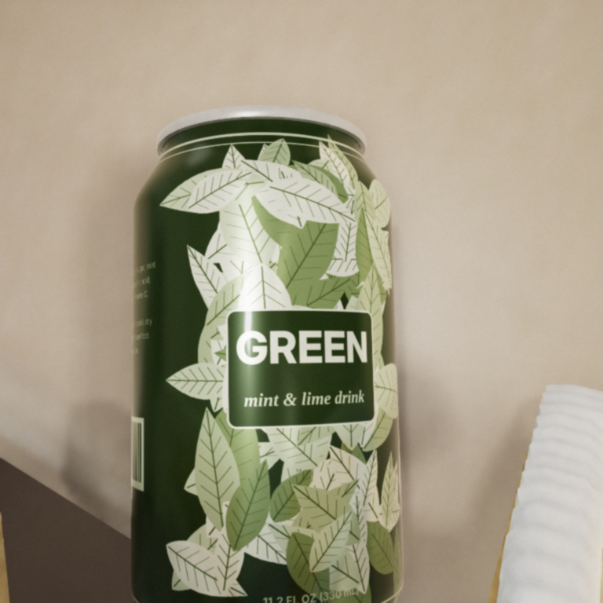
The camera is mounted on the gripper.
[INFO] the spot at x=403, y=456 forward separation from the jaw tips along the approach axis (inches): 1.1
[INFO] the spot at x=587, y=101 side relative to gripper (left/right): right
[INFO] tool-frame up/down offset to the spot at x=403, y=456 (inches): down: 1.5
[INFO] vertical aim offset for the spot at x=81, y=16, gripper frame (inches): up: 3.0
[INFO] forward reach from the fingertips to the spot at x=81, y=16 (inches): 4.4
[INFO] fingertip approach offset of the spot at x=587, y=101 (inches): 2.9
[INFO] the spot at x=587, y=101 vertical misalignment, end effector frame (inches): up: 2.2
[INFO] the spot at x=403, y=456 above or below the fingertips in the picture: below
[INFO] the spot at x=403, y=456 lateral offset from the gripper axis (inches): right: 1.5
